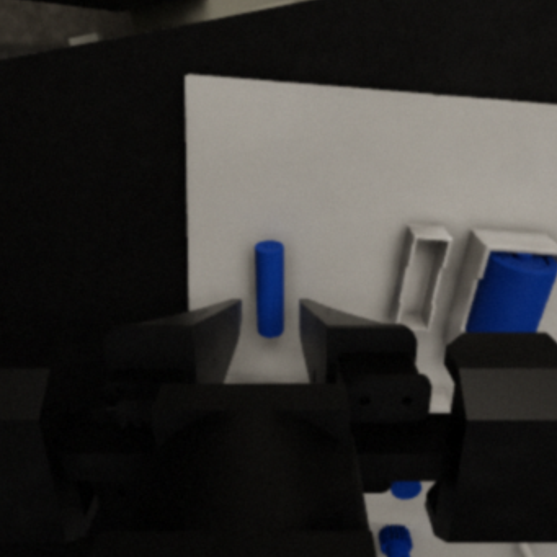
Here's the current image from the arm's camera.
Q1. From the camera, how far is the slim blue cylinder at column 263, row 252?
A1. Approximately 0.22m

Q2. Find which of the surface at column 440, row 180 and the surface at column 556, row 520 lies farther from the camera.
A2. The surface at column 440, row 180

Q3. If I drew a straight line from the surface at column 146, row 87 to the slim blue cylinder at column 263, row 252, how long would it be?
A3. Approximately 0.09m

Q4. In this image, which is closer: the surface at column 62, row 497 or the surface at column 178, row 182?
A4. The surface at column 62, row 497

Q5. Checking: how far is the surface at column 394, row 97 from my camera right now?
A5. Approximately 0.19m

Q6. I'm trying to figure out how much farther back the surface at column 425, row 548 is than the surface at column 146, row 87. Any idea?
A6. Approximately 0.15m

Q7. What's the spatial distance between the surface at column 178, row 182 and the surface at column 394, row 97?
A7. Approximately 0.11m

